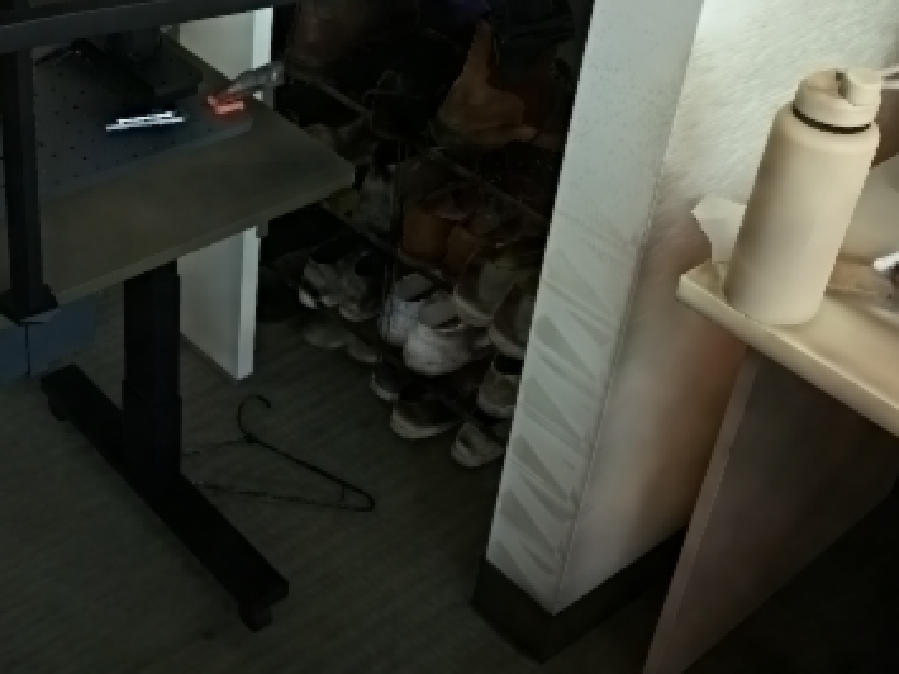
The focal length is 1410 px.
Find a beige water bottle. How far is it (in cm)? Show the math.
Location: (786, 277)
Edges: (762, 158), (858, 198)
Size in the image = √((858 − 762)² + (198 − 158)²) = 104 px
Real size ≈ 9.1 cm
Distance = focal length × real size ÷ size in the image = 1410 × 9.1 ÷ 104 = 123.4 cm
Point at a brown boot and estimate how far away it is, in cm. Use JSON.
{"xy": [464, 120], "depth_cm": 185.6}
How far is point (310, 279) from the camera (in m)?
2.41
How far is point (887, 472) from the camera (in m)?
2.19
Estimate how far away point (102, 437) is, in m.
2.18
